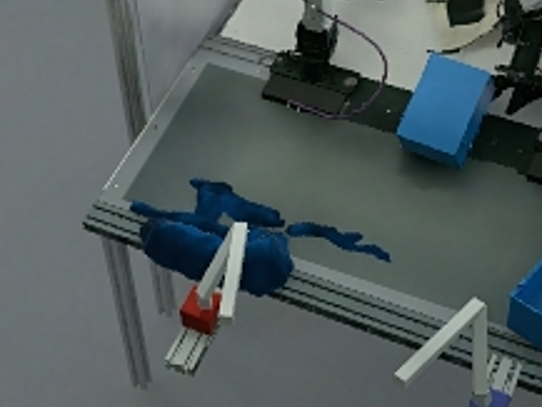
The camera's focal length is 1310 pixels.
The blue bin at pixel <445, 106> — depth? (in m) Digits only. 2.75
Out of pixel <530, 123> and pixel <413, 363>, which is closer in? pixel <413, 363>
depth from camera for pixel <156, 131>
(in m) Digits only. 2.91
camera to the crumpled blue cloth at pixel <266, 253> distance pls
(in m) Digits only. 2.59
